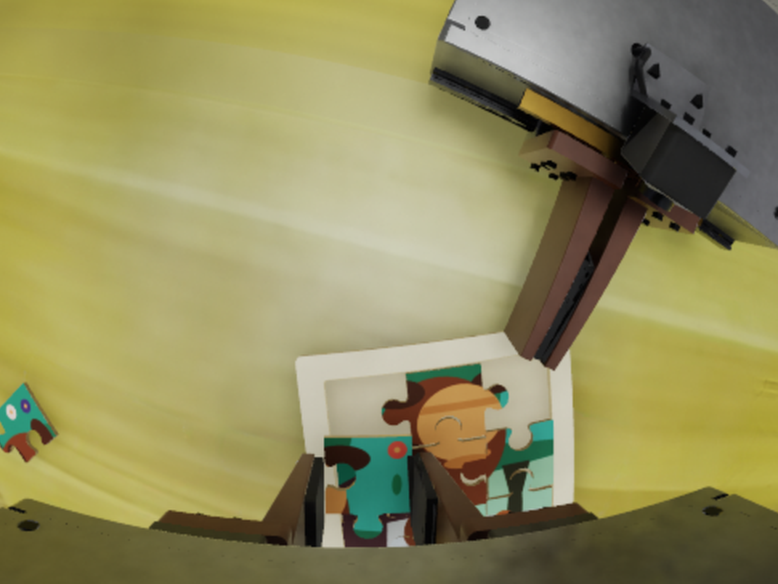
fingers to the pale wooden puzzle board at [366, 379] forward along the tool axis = 0.026 m.
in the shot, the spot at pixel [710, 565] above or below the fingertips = Below.
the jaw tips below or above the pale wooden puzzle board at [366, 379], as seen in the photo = Below.
